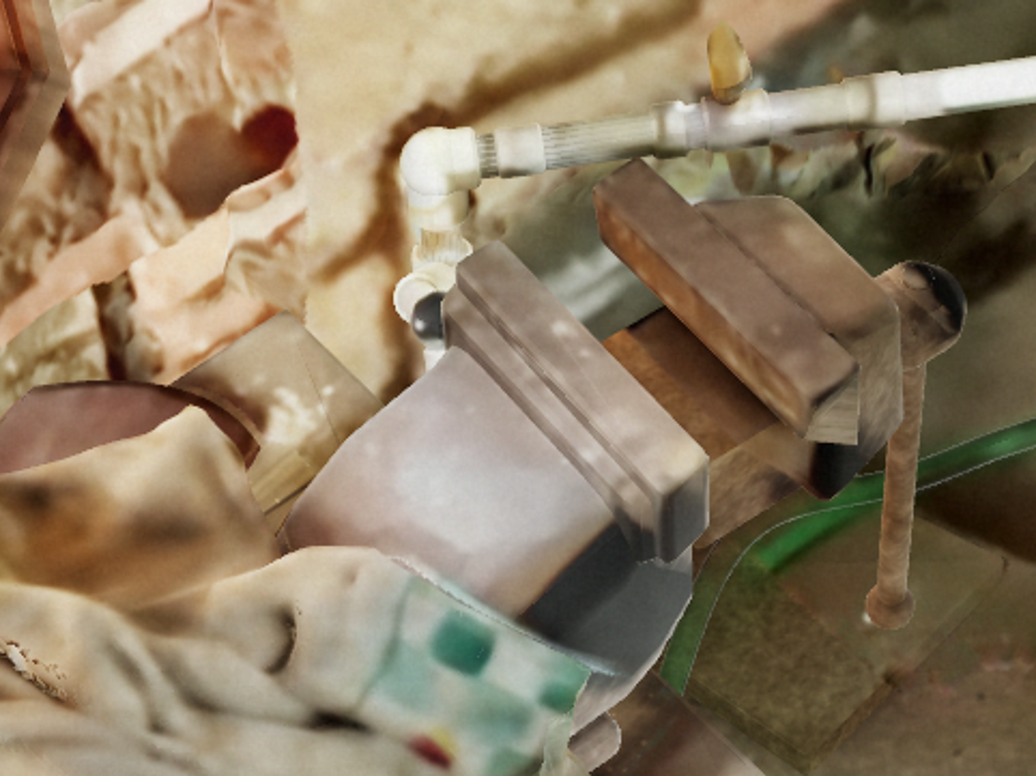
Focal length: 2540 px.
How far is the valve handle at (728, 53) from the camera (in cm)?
138.0
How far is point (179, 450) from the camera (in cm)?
72.1
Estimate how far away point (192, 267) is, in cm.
127.5
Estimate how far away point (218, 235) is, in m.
1.277
